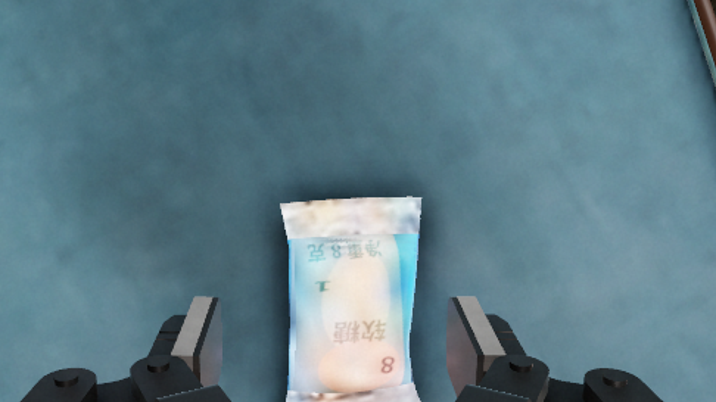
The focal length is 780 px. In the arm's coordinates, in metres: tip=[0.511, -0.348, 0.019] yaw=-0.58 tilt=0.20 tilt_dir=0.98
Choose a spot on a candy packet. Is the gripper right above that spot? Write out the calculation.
Candy packet: at (358, 295)
Going straight down, the gripper lands at: (332, 311)
Error right in the picture ~ 0.008 m
Error up in the picture ~ 0.004 m
Picture right, in the arm's axes = (cos(yaw), sin(yaw)) = (cos(-0.58), sin(-0.58)) = (0.836, -0.548)
Picture up, in the arm's axes = (-sin(yaw), cos(yaw)) = (0.548, 0.836)
Move = error right * picture right + error up * picture up = 0.008 * (0.836, -0.548) + 0.004 * (0.548, 0.836) = (0.009, -0.001) m
Goal = tip + move = (0.511, -0.348) + (0.009, -0.001) = (0.520, -0.349) m
Length of the move = sqrt(0.009**2 + (-0.001)**2) = 0.009 m
Lined up (within 0.02 m)? 0.009 < 0.02, so yes
